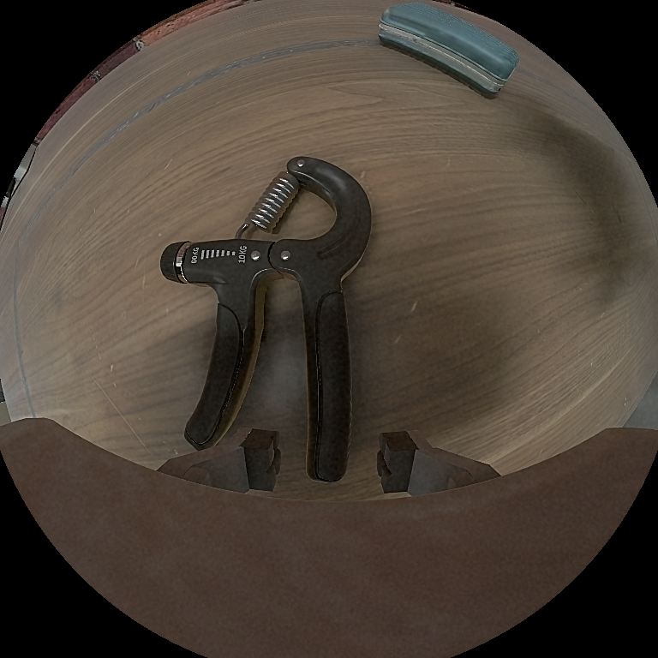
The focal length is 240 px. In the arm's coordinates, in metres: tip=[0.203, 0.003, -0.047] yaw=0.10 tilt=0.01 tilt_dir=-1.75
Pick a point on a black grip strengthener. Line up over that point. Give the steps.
Black grip strengthener: pixel (340, 248)
Going straight down, the gripper lands at: (329, 438)
Offset right in the image: about 0.003 m
Offset up in the image: about 0.079 m
Image right, in the arm's axes = (cos(yaw), sin(yaw)) = (cos(0.10), sin(0.10)) = (0.995, 0.100)
Image up, in the arm's axes = (-sin(yaw), cos(yaw)) = (-0.100, 0.995)
Move = offset right * image right + offset up * image up = 0.003 * (0.995, 0.100) + 0.079 * (-0.100, 0.995) = (-0.005, 0.079) m
Goal = tip + move = (0.203, 0.003) + (-0.005, 0.079) = (0.198, 0.082) m
Distance to move = sqrt((-0.005)^2 + 0.079^2) = 0.079 m
Lined up before the move (within 0.02 m)? 0.079 >= 0.02, so no
